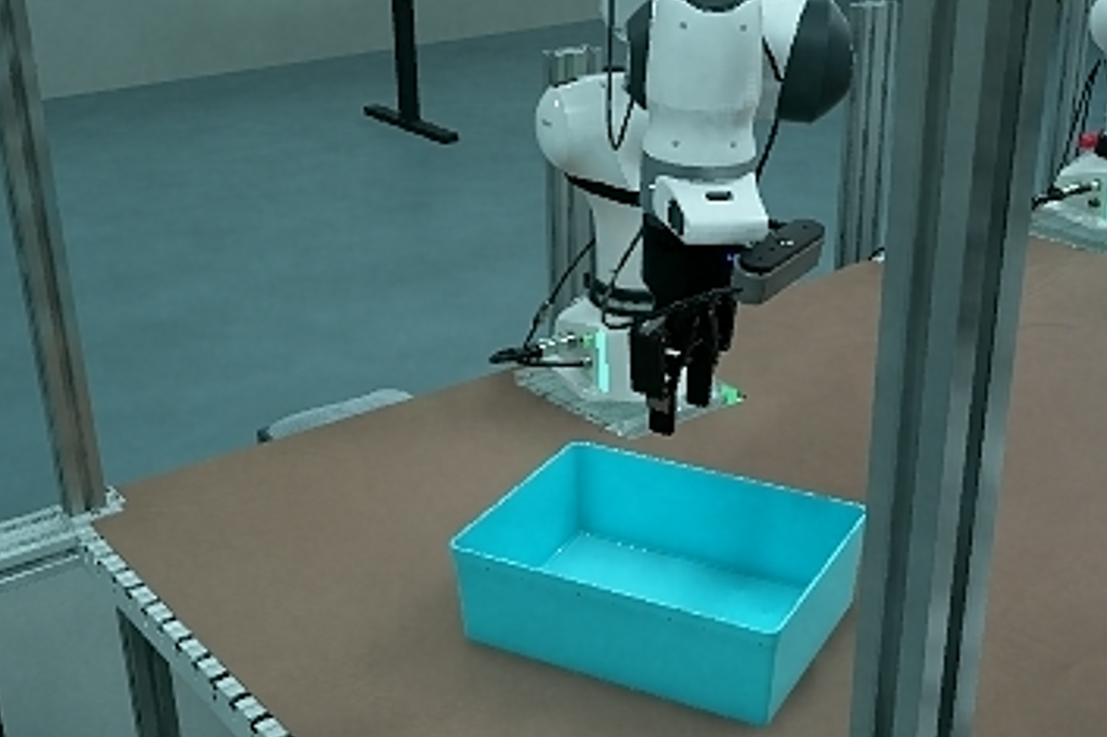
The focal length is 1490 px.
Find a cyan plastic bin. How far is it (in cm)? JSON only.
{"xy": [603, 519], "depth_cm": 156.9}
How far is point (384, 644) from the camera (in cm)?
140.1
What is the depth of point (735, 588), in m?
1.483
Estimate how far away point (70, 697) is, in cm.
258.3
